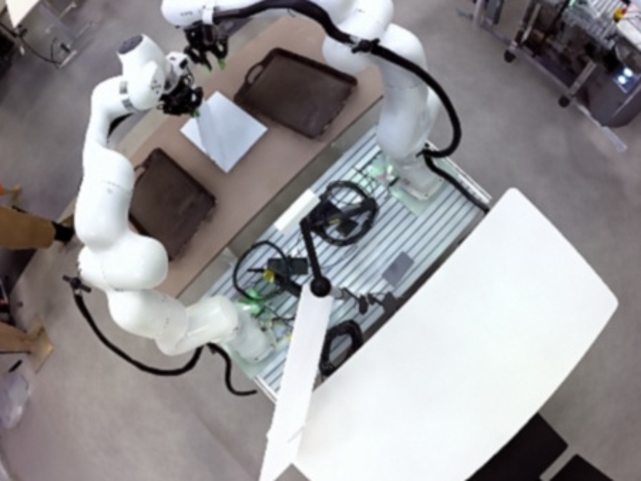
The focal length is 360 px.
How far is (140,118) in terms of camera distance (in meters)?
2.475

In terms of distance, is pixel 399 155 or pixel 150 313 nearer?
pixel 150 313

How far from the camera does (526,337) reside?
100.7 cm

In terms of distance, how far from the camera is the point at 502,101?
2.030m

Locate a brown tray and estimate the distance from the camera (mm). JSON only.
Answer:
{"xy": [319, 88], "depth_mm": 1213}

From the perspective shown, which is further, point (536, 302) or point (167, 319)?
point (536, 302)

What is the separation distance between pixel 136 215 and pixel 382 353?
102.0 centimetres

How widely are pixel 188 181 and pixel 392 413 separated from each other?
1058 mm

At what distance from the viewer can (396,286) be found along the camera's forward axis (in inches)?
47.15

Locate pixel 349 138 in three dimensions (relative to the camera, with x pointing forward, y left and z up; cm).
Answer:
(214.4, -17.9, 62.5)

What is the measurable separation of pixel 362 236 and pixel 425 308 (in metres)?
0.326

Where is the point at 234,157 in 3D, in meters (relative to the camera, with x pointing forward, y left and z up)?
(1.213, 0.301, 0.292)

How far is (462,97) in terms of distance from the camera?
2078mm

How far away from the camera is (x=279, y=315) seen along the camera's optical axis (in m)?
1.250

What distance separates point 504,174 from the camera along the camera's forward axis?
1.945 meters

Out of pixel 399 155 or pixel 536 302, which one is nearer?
pixel 399 155

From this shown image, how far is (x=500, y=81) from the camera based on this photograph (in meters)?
2.056

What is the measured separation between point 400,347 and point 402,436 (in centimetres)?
29.8
